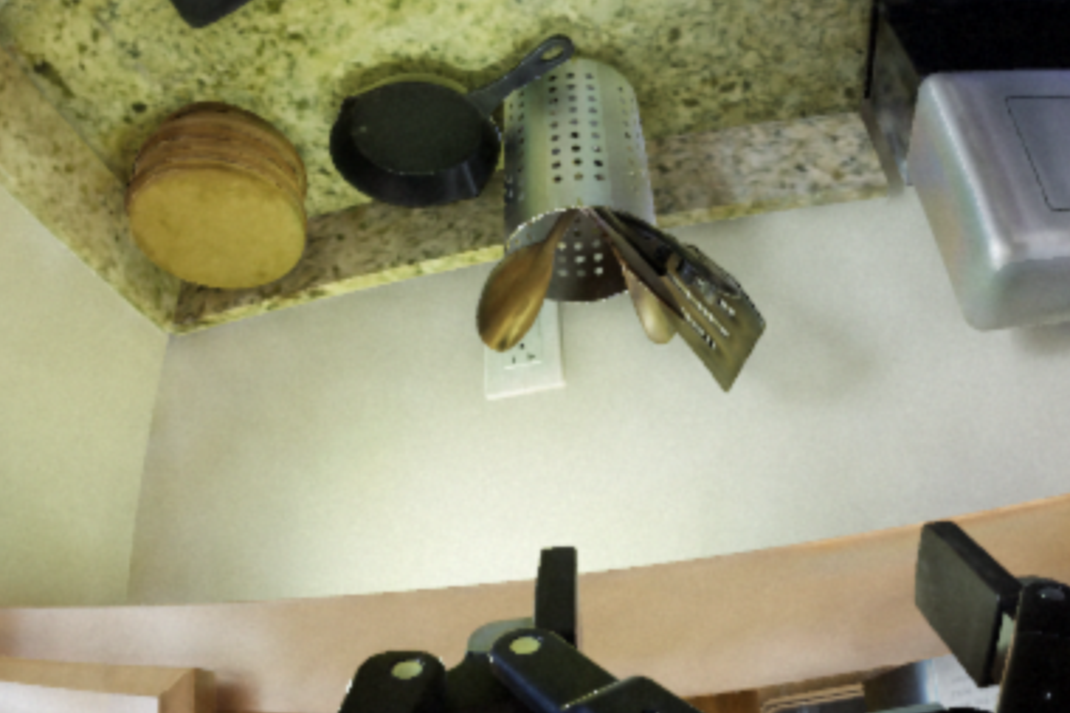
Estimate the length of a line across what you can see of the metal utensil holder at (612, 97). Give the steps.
Actual span ≈ 11.1 cm
Edge pixels: (504, 163), (641, 140)
Span in the image = √((641 - 504)² + (163 - 140)²) = 139 px
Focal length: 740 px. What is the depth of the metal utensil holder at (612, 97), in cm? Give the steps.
Depth = focal length · actual span / span in the image = 740 · 11.1 / 139 = 59.1 cm
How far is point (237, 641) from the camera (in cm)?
23.5
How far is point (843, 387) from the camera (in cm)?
56.4
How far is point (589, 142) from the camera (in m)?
0.532
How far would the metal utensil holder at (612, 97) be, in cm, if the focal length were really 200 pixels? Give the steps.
Depth = focal length · actual span / span in the image = 200 · 11.1 / 139 = 16.0 cm
